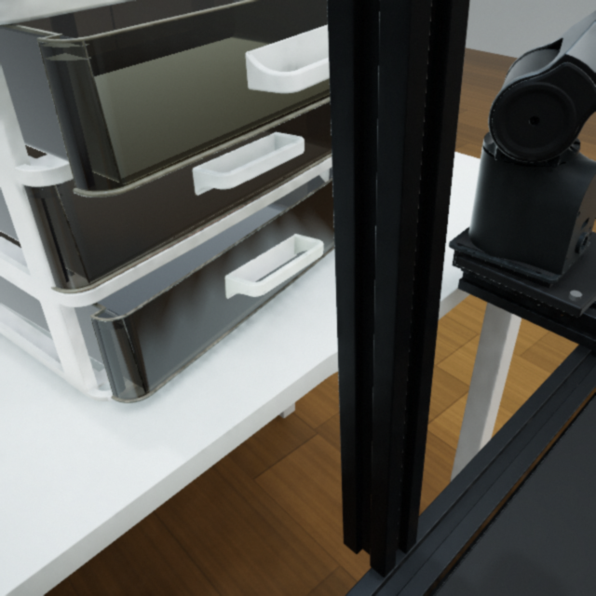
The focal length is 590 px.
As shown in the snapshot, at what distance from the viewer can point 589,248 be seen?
523 mm

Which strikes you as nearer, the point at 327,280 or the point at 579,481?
the point at 579,481

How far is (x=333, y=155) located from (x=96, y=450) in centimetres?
31.8

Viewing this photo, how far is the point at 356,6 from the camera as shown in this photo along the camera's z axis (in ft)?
0.553

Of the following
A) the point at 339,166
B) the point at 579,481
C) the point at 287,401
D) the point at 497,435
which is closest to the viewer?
the point at 339,166

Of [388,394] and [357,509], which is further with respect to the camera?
[357,509]

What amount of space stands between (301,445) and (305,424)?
0.066 m

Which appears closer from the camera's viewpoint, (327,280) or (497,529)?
(497,529)

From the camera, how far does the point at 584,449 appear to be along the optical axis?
1.270ft

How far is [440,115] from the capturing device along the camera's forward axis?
0.187 metres

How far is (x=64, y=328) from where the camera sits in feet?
1.416

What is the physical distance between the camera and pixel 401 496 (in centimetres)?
30.8

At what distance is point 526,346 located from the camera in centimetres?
162.6

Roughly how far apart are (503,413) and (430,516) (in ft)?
3.819

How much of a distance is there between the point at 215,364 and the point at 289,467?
0.878m

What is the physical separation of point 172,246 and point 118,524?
0.659 feet

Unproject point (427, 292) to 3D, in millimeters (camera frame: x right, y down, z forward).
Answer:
(50, -2, 227)

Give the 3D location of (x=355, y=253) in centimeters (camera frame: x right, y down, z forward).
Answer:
(2.1, -1.6, 21.7)

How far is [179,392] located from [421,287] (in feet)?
0.965

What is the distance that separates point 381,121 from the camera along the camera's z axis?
0.179 metres

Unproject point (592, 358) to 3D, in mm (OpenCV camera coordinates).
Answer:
(235, 48, 475)

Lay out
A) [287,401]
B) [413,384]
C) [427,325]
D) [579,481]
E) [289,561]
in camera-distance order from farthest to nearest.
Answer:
[289,561] > [287,401] > [579,481] > [413,384] > [427,325]

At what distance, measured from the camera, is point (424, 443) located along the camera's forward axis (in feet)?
0.943
